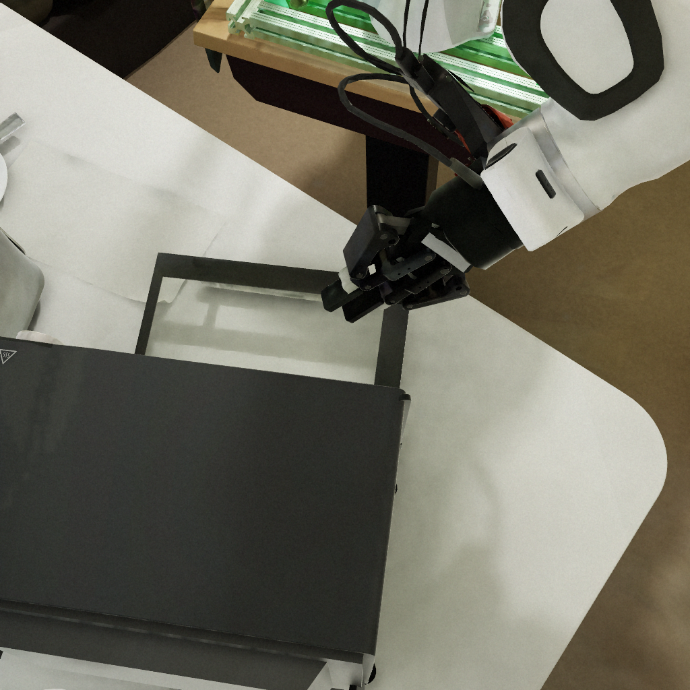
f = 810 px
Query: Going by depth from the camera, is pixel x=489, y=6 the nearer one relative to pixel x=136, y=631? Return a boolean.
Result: false
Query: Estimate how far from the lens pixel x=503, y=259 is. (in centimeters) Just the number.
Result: 182.5
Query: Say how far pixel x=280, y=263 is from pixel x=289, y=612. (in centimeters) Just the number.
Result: 47.1
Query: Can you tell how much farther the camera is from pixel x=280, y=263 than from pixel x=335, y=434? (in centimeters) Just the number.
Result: 31.8
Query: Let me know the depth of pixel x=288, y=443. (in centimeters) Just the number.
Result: 61.1
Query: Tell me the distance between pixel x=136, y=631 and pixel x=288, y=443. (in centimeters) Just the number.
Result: 17.0
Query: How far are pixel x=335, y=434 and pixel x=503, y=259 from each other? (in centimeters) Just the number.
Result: 129.2
